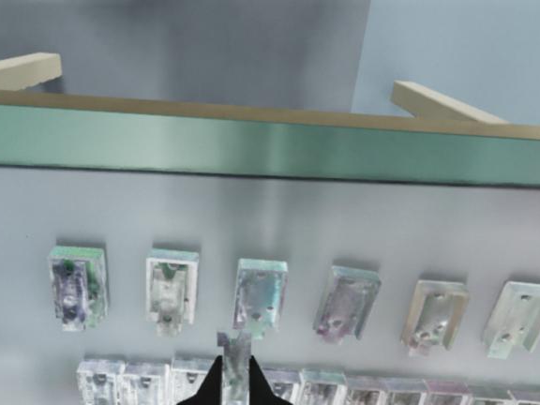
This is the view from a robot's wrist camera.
Question: Estimate depth: the spot at 425,205.
1: 0.034 m
2: 0.016 m
3: 0.156 m
4: 0.073 m
Answer: 3

Question: Is the spot at 249,88 located more distant from the camera compared to the small translucent insert at pixel 238,353?
1: No
2: Yes
Answer: 2

Question: Say the depth of the spot at 40,297.
1: 0.439 m
2: 0.164 m
3: 0.719 m
4: 0.268 m
Answer: 2

Question: Can you measure the translucent housing at pixel 248,295 to the small translucent insert at pixel 238,353?
1: 0.014 m
2: 0.027 m
Answer: 2

Question: Guess how far the translucent housing at pixel 248,295 is from the lens.
1: 0.084 m
2: 0.166 m
3: 0.042 m
Answer: 2

Question: I need the actual distance from the spot at 425,205 to the spot at 422,286, not the on-screen one.
1: 0.084 m
2: 0.033 m
3: 0.053 m
Answer: 2

Question: I want to know how far the spot at 292,248 is from the spot at 339,82.
1: 1.394 m
2: 2.684 m
3: 0.724 m
4: 5.169 m
Answer: 3

